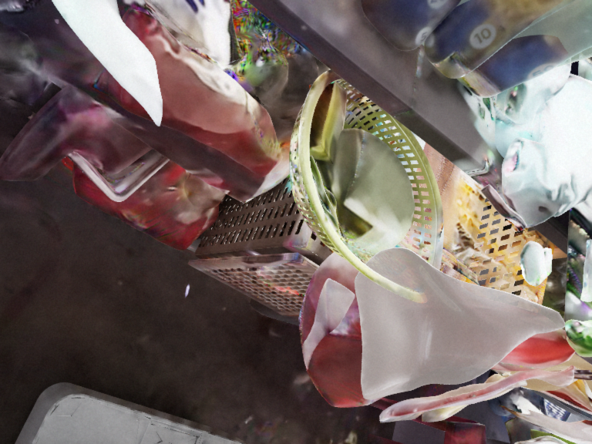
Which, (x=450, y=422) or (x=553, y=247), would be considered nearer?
(x=553, y=247)

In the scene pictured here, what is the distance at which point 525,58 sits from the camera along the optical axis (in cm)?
51.6

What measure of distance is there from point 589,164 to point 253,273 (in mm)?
605

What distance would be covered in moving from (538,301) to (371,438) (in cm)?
84.8

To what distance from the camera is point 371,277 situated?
0.510 metres

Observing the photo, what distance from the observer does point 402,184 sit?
1.975ft

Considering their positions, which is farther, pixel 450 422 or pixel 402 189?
pixel 450 422

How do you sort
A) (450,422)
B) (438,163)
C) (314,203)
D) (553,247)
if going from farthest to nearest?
(450,422)
(438,163)
(553,247)
(314,203)

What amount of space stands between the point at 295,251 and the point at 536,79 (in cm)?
42.7

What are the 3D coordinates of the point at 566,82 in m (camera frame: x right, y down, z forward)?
(0.366, -0.188, 0.617)

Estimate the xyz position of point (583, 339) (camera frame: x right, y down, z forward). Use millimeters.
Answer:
(287, 117, 454)

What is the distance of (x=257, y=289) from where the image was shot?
3.451 feet

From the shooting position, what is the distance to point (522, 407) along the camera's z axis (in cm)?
177.5

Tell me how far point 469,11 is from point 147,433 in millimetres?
929

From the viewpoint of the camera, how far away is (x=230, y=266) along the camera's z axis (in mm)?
938

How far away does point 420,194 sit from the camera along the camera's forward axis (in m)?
0.621

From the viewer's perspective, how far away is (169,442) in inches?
37.26

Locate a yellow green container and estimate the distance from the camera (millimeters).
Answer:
(298, 179), 513 millimeters
